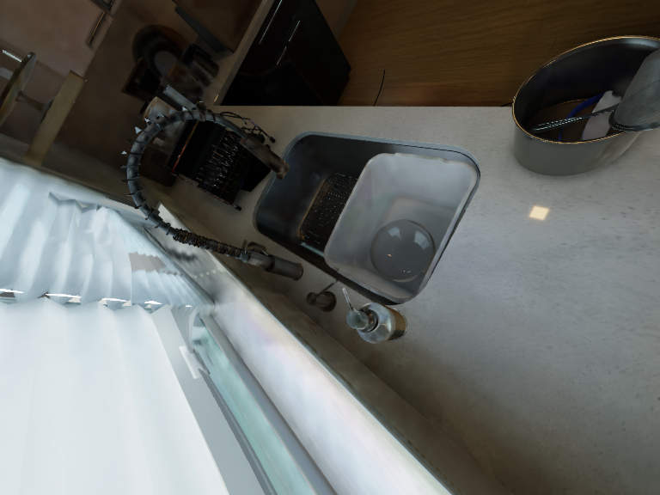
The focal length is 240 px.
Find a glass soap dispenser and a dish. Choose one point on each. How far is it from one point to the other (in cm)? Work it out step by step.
Glass soap dispenser: at (375, 330), depth ≈ 37.8 cm
Dish: at (392, 243), depth ≈ 77.4 cm
Difference across the image ≈ 19.6 cm
Depth difference = 77.4 - 37.8 = 39.6 cm
Straight-line distance = √(difference across the image² + depth difference²) = √(19.6² + 39.6²) = 44.2 cm
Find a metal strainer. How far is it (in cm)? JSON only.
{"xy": [638, 119], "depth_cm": 28.3}
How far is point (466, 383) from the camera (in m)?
0.40
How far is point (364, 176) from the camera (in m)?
0.70
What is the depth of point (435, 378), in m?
0.43
